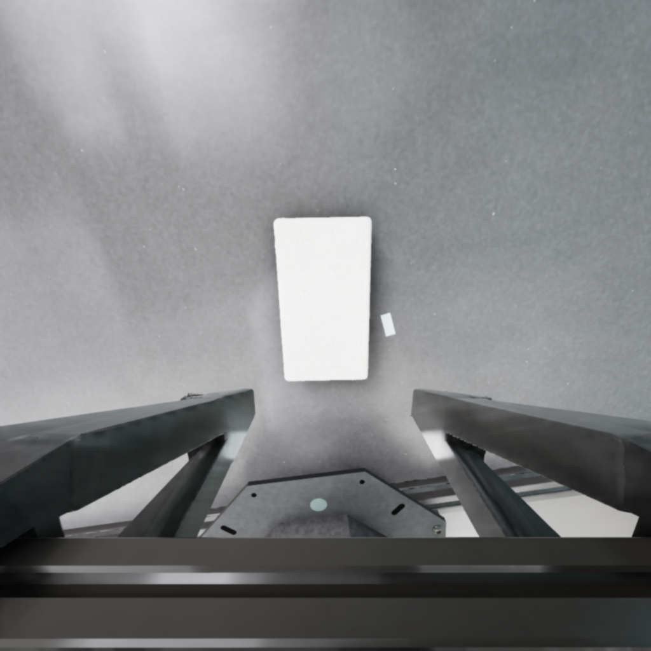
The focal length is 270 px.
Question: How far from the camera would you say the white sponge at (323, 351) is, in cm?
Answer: Approximately 18 centimetres.

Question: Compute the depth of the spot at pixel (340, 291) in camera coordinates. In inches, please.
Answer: Close to 7 inches.

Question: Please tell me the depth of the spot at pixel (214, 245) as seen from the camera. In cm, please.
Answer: It's roughly 19 centimetres from the lens.

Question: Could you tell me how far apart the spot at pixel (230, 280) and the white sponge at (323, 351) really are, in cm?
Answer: Roughly 9 centimetres in a straight line.

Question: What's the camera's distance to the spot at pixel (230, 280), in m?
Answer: Depth: 0.20 metres.

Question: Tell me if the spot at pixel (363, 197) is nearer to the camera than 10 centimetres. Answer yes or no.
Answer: No.

